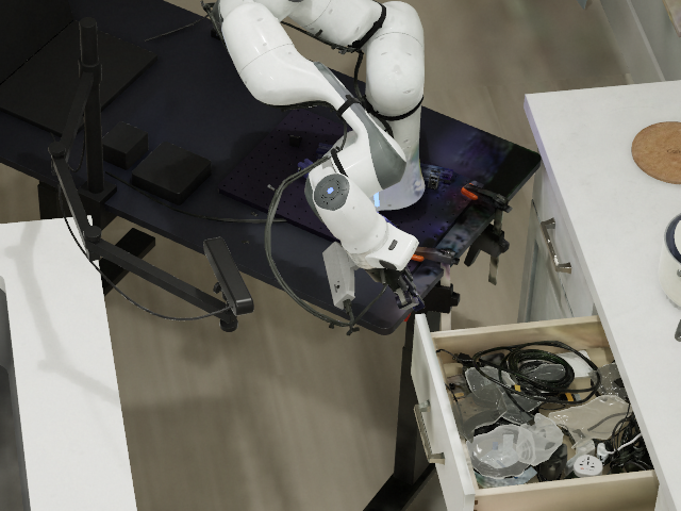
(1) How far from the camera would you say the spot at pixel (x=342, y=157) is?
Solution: approx. 426 cm
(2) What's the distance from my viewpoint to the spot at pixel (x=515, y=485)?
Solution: approx. 435 cm
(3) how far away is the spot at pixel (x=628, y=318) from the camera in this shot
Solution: approx. 452 cm
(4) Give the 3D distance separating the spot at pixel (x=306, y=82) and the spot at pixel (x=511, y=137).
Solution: approx. 212 cm
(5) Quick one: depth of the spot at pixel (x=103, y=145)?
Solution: approx. 492 cm
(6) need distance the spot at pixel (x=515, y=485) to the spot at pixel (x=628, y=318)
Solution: approx. 41 cm
